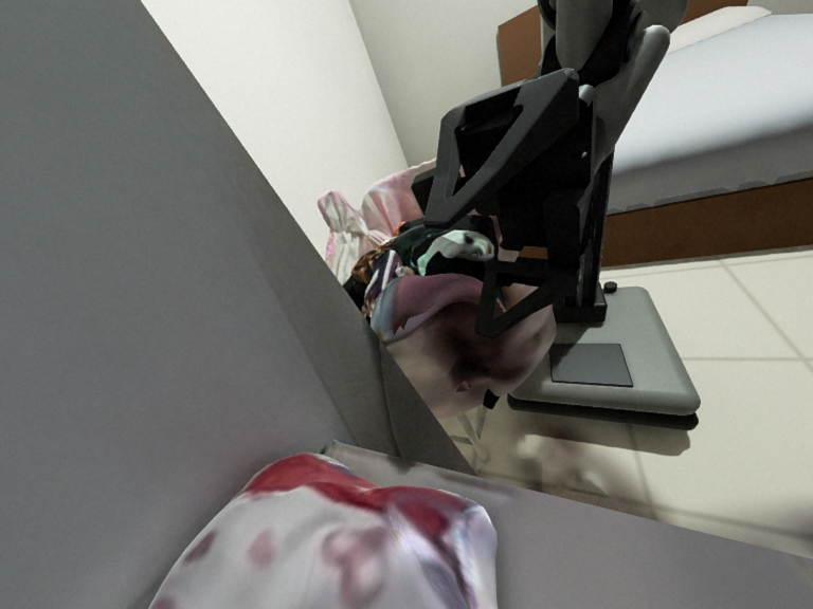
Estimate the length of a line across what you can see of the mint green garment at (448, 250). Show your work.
Actual span ≈ 15.5 cm
Edges: (420, 257), (489, 241)
Span in pixels = √((489 − 420)² + (257 − 241)²) = 71 px
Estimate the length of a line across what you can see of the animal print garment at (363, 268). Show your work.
Actual span ≈ 10.6 cm
Edges: (356, 281), (375, 249)
Span in pixels = √((375 − 356)² + (281 − 249)²) = 37 px
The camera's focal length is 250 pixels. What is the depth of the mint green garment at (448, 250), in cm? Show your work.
Distance from the camera = focal length × actual span / span in pixels = 250 × 15.5 / 71 = 54.6 cm
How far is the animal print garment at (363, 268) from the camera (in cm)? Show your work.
Distance from the camera = focal length × actual span / span in pixels = 250 × 10.6 / 37 = 71.6 cm
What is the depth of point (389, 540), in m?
0.074
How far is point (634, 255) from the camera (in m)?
1.185
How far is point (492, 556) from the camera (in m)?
0.098
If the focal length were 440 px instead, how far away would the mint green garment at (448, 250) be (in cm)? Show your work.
Distance from the camera = focal length × actual span / span in pixels = 440 × 15.5 / 71 = 96.1 cm
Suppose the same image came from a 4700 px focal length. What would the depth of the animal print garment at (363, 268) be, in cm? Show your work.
Distance from the camera = focal length × actual span / span in pixels = 4700 × 10.6 / 37 = 1346.5 cm
